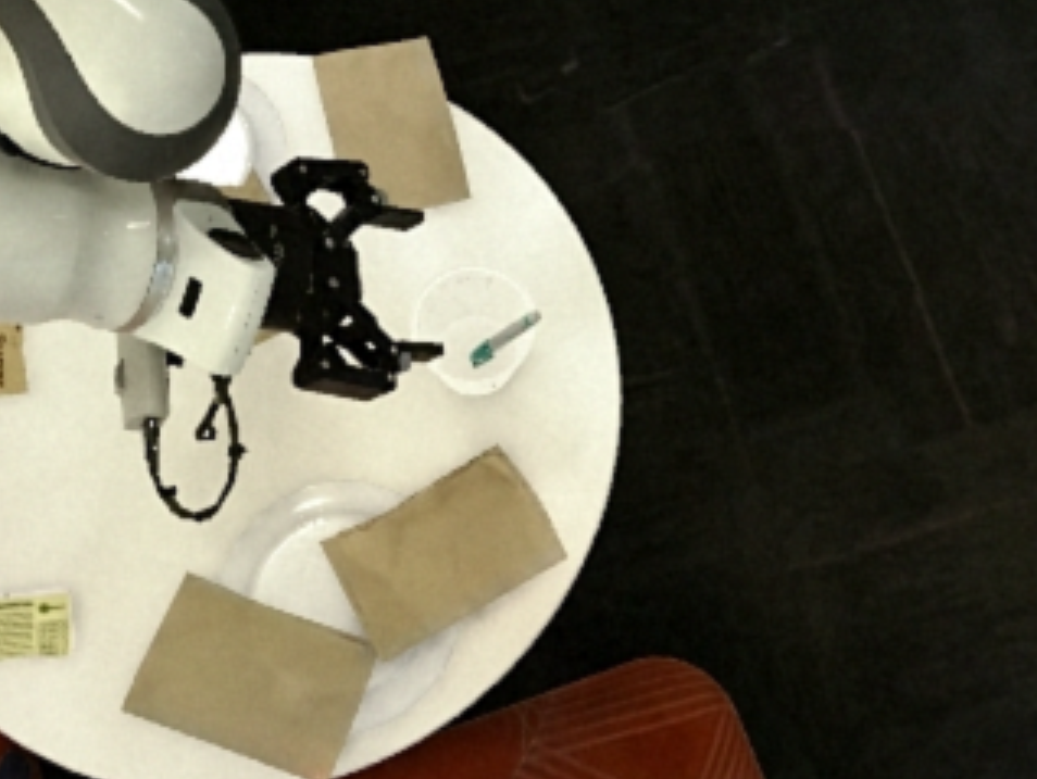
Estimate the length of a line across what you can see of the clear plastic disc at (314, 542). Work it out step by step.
True span ≈ 10.5 cm
Edge pixels: (291, 612), (336, 479)
Span in pixels = √((336 - 291)² + (612 - 479)²) = 140 px
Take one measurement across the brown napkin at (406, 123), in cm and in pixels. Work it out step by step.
True span ≈ 10.3 cm
Edge pixels: (332, 141), (449, 114)
Span in pixels = √((449 - 332)² + (141 - 114)²) = 120 px
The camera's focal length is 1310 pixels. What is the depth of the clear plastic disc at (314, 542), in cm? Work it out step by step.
Depth = focal length × true span / span in pixels = 1310 × 10.5 / 140 = 98.2 cm
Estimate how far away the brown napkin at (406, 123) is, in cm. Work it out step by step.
Depth = focal length × true span / span in pixels = 1310 × 10.3 / 120 = 112.4 cm
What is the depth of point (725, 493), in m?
1.766
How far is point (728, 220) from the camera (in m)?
1.888
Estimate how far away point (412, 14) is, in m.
1.964
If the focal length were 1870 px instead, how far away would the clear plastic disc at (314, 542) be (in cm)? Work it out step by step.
Depth = focal length × true span / span in pixels = 1870 × 10.5 / 140 = 140.2 cm
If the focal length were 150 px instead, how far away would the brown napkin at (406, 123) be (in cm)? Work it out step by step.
Depth = focal length × true span / span in pixels = 150 × 10.3 / 120 = 12.9 cm
